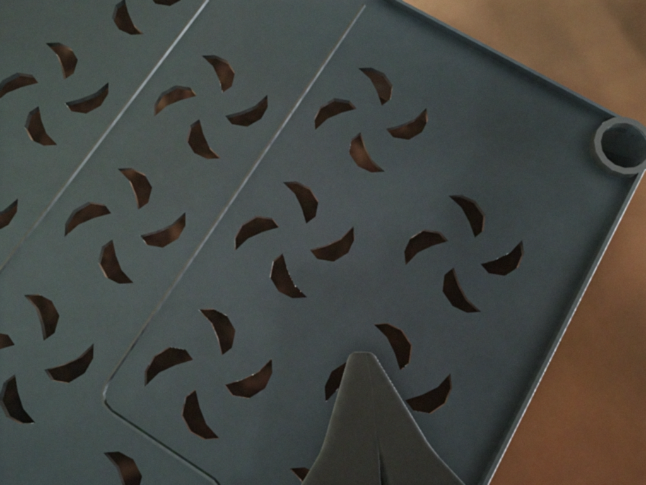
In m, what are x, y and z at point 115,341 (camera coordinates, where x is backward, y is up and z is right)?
(-0.140, -0.025, -0.052)

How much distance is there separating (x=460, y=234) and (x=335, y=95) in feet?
0.170

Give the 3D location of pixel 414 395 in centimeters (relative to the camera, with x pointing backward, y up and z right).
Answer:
(-13.8, -3.8, 2.2)

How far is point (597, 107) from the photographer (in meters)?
0.155

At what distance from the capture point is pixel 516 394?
0.455ft

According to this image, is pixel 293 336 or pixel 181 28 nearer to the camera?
pixel 293 336

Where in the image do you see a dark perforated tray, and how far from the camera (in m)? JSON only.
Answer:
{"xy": [554, 164], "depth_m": 0.153}

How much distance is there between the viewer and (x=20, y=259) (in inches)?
5.70

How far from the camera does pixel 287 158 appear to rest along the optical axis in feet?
0.500

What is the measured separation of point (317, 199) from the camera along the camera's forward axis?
0.492 ft

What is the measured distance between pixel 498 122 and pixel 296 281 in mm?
71

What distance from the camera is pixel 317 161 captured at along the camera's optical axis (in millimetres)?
152

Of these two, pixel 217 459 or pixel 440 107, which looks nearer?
pixel 217 459

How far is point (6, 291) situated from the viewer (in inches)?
5.63

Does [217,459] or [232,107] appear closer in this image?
[217,459]

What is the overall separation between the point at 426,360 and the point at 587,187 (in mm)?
65

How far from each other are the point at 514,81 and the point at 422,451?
117 mm

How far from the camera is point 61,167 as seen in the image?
151 millimetres
